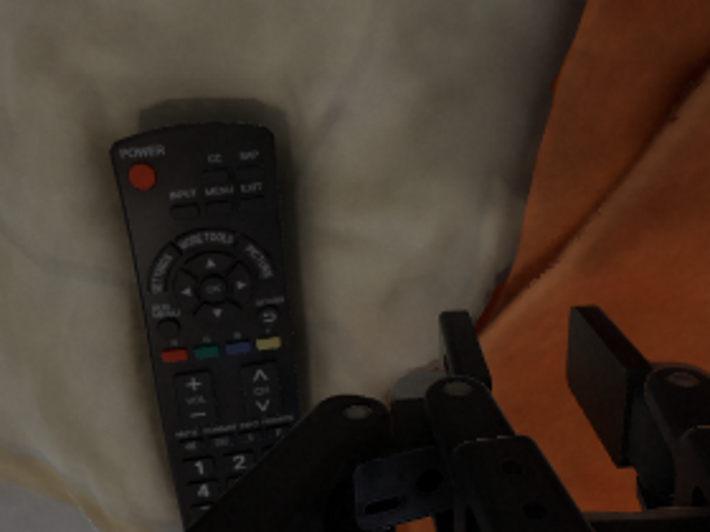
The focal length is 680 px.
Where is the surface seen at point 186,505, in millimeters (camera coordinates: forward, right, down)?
(257, -63, 90)

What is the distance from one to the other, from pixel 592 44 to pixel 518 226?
0.213 ft

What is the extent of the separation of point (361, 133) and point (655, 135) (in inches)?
3.34

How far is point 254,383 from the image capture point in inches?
9.44

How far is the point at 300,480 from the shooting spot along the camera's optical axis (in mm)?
99

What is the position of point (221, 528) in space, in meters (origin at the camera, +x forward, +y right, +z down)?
(0.090, -0.017, 0.035)

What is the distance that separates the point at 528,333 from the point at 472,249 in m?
0.033

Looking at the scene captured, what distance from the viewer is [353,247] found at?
23.1cm

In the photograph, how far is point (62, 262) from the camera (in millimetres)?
240

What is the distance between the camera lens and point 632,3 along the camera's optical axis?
17.5cm

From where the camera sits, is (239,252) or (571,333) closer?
(571,333)

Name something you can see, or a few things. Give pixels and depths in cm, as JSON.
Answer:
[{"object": "black remote", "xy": [226, 353], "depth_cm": 23.5}]

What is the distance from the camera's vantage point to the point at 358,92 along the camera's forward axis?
0.678 ft

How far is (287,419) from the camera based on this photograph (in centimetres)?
25.0

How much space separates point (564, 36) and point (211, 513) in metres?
0.173

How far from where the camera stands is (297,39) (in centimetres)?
20.5
